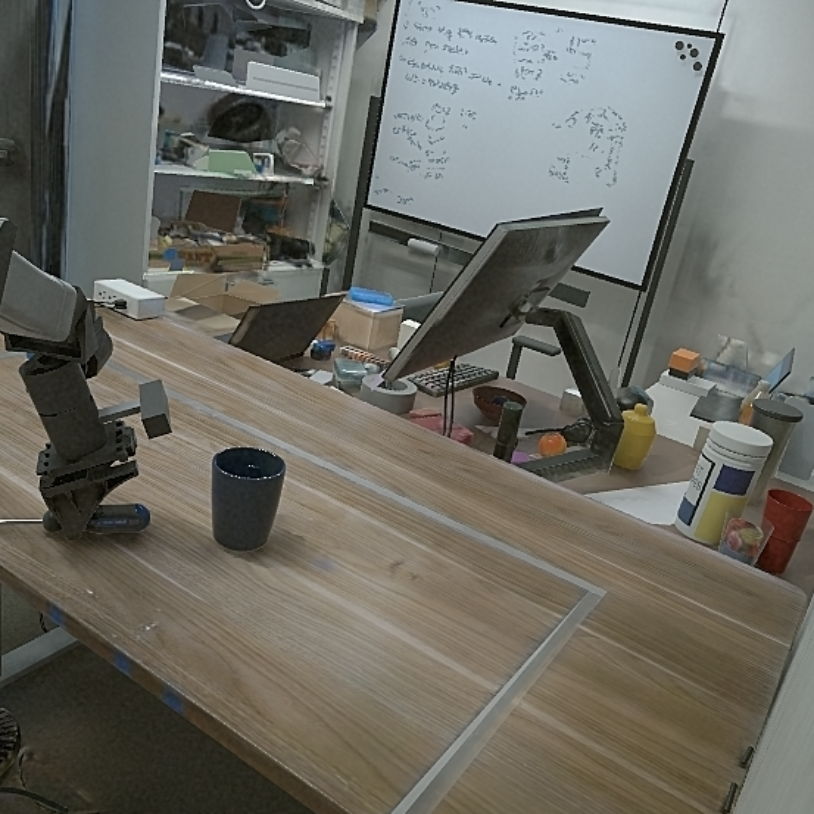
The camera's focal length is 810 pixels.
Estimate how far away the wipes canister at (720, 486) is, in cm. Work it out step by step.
True size ≈ 22.8 cm
Opposite edges: (698, 541), (746, 425)
Apparent size = √((746 - 698)² + (541 - 425)²) = 126 px
Distance from the camera = focal length · true size / apparent size = 810 · 22.8 / 126 = 146.6 cm
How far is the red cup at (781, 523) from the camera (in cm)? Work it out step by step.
True size ≈ 14.5 cm
Opposite edges: (766, 571), (792, 493)
Apparent size = √((792 - 766)² + (571 - 493)²) = 82 px
Distance from the camera = focal length · true size / apparent size = 810 · 14.5 / 82 = 143.2 cm
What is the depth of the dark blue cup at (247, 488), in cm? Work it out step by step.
True size ≈ 12.5 cm
Opposite edges: (244, 551), (249, 447)
Apparent size = √((249 - 244)² + (551 - 447)²) = 104 px
Distance from the camera = focal length · true size / apparent size = 810 · 12.5 / 104 = 97.4 cm
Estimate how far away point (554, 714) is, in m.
0.80
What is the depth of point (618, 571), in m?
1.09
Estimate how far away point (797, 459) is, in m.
1.95
